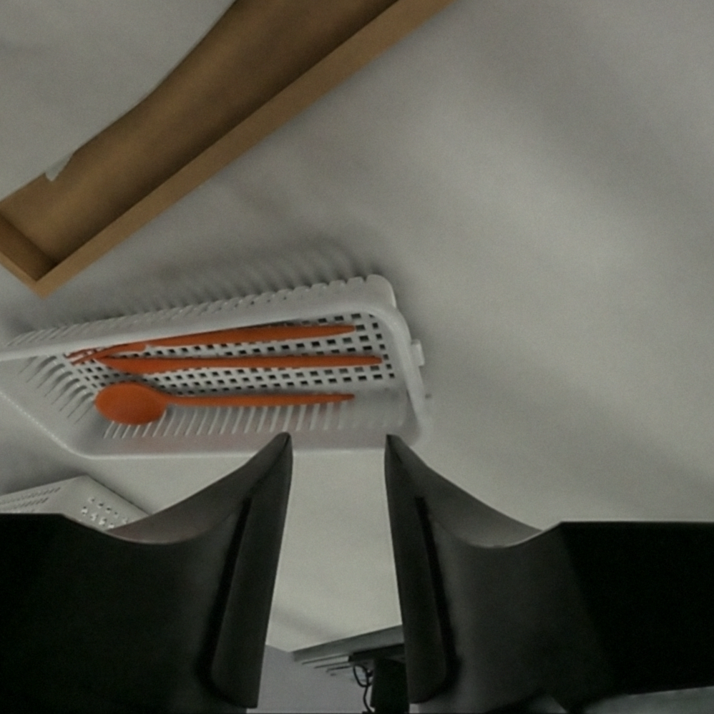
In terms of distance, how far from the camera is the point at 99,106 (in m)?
0.159

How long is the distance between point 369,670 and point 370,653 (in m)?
0.087

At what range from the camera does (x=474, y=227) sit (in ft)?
0.593

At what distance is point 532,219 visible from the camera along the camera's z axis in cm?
17.4

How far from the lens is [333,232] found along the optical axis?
194 millimetres

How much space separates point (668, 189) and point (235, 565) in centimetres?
19.2

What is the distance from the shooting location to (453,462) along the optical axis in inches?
11.84

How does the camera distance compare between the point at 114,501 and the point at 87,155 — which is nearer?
the point at 87,155

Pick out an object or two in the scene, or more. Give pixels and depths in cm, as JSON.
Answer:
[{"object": "small white tray", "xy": [73, 437], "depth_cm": 30.4}, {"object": "orange knife", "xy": [159, 363], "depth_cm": 26.8}, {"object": "orange spoon", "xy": [113, 397], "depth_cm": 29.1}, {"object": "wooden tray", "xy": [382, 36], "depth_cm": 12.1}, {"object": "orange fork", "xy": [261, 332], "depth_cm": 23.0}]

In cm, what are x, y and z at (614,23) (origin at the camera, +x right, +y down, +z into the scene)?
(8.0, -10.3, 12.9)

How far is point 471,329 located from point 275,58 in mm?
145

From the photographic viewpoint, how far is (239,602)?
0.283ft

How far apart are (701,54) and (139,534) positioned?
0.650 feet

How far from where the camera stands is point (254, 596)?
0.316 ft

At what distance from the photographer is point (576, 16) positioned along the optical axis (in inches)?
5.11

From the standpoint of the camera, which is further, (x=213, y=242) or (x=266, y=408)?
(x=266, y=408)

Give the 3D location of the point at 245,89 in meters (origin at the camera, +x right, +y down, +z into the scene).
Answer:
(-0.041, -0.098, 0.153)

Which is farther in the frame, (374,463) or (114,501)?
(114,501)
